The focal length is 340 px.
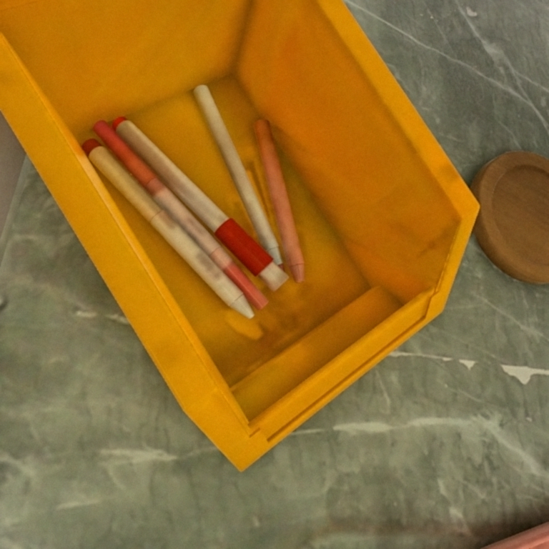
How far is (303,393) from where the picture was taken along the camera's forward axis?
0.131 meters

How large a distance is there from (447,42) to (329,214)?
176 millimetres

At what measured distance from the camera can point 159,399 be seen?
6.32 inches

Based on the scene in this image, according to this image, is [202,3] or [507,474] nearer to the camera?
[202,3]

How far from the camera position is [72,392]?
0.153 metres

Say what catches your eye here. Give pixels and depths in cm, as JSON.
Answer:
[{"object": "salmon pen", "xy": [287, 214], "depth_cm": 17.9}, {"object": "white pen", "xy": [210, 110], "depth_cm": 18.0}]

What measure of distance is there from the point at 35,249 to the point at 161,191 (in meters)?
0.065

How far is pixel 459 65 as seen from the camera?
0.804 ft

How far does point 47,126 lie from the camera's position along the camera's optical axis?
0.309 feet

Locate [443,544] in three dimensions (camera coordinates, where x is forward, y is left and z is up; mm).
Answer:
(178, -88, -141)

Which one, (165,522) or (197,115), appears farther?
(197,115)

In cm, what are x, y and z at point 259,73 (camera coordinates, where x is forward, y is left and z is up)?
(17.5, 0.8, 10.4)

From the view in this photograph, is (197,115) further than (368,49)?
Yes

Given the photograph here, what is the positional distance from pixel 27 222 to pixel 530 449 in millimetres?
299

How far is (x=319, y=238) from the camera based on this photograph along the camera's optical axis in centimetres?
18.9

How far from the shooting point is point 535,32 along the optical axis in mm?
271

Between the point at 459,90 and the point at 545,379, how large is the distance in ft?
0.661

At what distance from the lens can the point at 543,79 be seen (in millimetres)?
263
